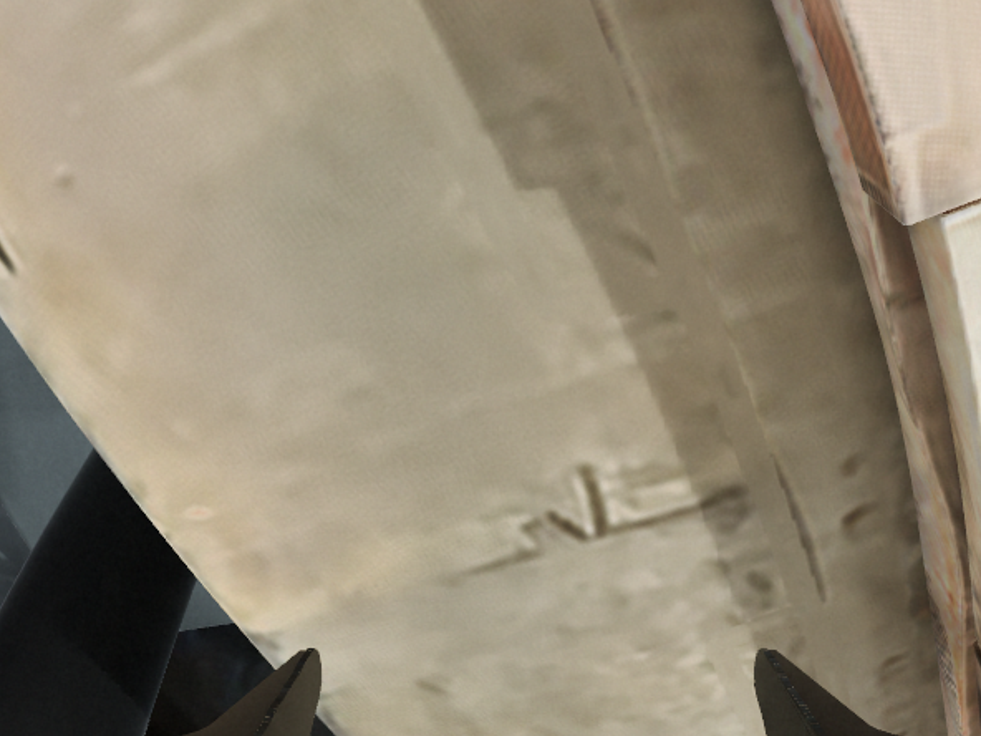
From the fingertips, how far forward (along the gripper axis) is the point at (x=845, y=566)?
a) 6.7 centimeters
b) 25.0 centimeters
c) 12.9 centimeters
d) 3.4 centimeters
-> c
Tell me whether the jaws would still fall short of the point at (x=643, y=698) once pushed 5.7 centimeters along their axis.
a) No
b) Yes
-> b
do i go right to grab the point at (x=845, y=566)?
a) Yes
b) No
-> a
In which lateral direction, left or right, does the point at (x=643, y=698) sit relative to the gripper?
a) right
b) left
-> a
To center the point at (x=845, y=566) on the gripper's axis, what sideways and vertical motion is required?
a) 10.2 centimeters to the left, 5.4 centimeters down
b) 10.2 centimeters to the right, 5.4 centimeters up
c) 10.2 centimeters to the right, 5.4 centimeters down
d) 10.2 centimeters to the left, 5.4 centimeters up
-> c
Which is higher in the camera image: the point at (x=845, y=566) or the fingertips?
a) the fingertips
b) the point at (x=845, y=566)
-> b
